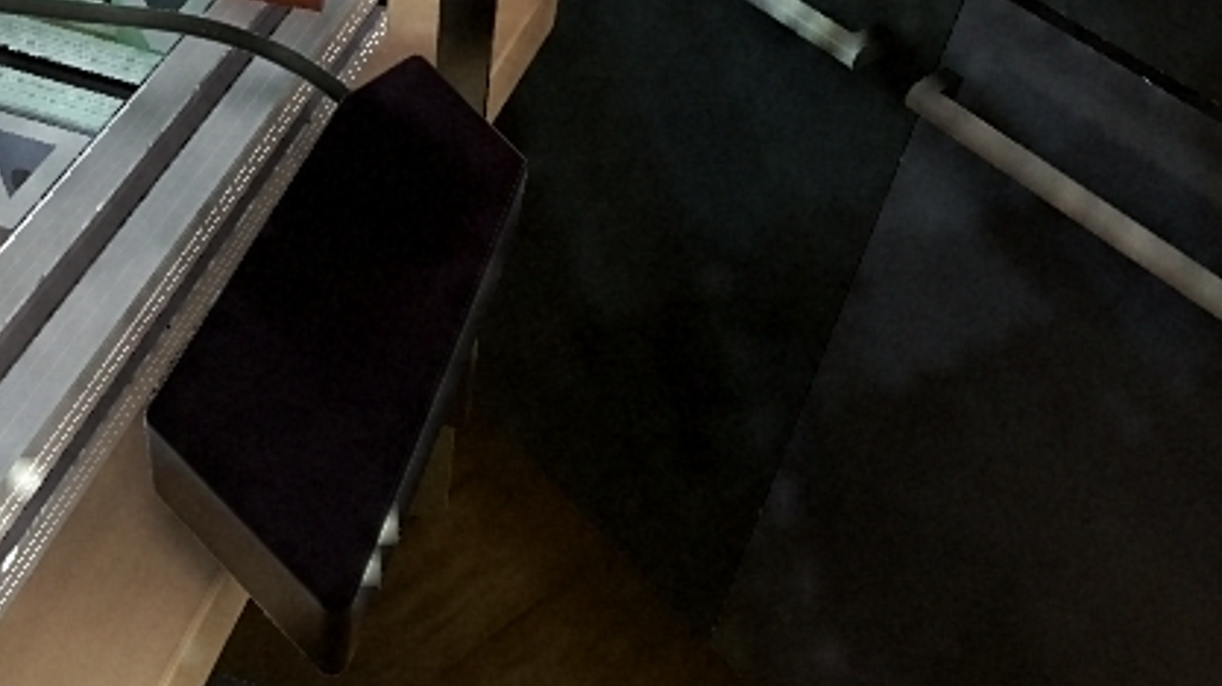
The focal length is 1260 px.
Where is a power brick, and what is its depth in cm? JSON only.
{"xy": [394, 268], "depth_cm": 31.4}
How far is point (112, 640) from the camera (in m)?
0.274
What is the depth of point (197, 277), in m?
0.334
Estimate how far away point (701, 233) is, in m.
0.745
